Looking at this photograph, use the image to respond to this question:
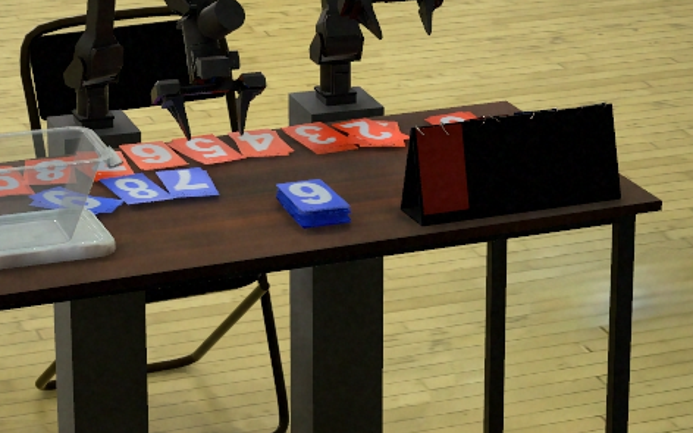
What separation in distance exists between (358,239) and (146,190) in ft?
1.385

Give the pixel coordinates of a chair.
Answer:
(232, 284)

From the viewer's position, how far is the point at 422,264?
6447mm

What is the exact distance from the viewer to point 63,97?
17.683 ft

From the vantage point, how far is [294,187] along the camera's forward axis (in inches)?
178.60

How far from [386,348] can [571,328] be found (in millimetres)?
426

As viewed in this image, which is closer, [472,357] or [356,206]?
[356,206]

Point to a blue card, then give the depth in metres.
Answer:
(198, 181), 4.645 metres

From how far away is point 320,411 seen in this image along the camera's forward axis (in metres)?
5.227

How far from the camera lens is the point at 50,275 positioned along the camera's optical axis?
424.1 centimetres

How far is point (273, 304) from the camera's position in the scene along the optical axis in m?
6.203

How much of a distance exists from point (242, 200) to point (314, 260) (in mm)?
267

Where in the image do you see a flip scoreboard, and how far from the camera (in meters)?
(568, 147), 4.536 meters

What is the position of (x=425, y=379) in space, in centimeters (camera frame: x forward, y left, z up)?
(579.2, -16.4, -34.1)

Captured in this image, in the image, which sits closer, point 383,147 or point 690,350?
point 383,147

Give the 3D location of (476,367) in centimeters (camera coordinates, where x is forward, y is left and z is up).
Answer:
(585.4, -27.5, -32.0)

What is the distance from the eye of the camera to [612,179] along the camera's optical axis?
456.8 cm

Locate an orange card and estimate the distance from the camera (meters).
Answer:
[253,146], 4.831 meters

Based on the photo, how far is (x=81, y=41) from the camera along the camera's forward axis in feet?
16.025

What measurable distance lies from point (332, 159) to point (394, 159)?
10.6 centimetres

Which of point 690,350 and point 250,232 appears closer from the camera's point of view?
point 250,232
